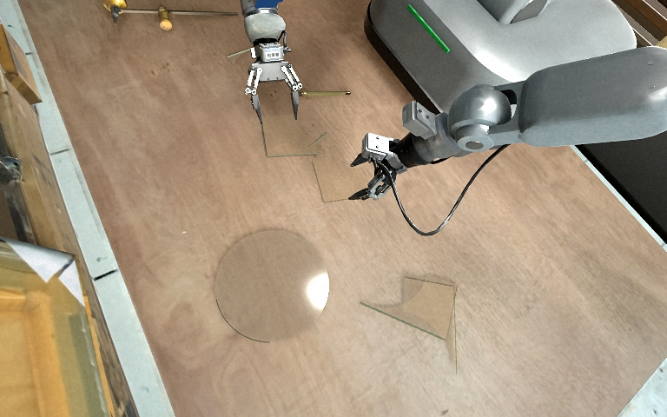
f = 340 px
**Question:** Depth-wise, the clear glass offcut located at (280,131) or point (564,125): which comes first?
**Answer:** point (564,125)

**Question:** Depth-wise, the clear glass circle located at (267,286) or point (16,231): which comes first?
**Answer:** point (16,231)

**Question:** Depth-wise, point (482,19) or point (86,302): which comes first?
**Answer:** point (86,302)

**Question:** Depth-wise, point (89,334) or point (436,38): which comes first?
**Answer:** point (89,334)

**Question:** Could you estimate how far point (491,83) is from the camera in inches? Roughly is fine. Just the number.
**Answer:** 29

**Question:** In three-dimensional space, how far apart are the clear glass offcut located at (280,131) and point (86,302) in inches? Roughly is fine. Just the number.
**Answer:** 18

